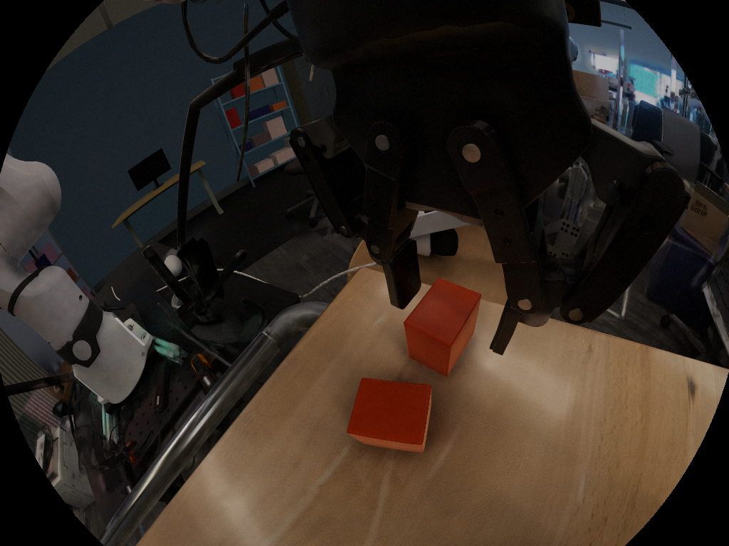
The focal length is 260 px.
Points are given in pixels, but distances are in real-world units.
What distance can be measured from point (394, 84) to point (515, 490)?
0.171 metres

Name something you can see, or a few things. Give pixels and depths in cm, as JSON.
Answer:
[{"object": "orange-red block", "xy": [449, 313], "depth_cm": 12.3}]

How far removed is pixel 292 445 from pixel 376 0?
0.579 ft

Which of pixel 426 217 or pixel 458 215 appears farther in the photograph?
pixel 426 217

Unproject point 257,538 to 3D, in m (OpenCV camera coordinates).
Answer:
(-0.057, 0.142, 0.078)

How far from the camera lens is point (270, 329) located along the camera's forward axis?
22.0cm

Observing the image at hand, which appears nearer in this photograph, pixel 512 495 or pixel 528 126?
pixel 528 126

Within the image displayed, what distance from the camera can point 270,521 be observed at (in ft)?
0.284

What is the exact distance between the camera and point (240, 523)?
8.4 centimetres

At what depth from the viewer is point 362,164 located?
0.396ft

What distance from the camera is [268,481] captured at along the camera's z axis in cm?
10.5

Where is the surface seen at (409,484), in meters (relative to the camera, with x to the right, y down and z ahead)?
(0.022, 0.103, 0.096)

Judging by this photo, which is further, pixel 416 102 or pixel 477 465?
pixel 477 465

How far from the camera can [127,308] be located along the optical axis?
0.461 m

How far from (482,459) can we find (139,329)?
57.9cm

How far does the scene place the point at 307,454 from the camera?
4.57 inches

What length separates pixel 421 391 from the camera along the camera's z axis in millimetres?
102

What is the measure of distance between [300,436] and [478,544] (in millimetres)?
112
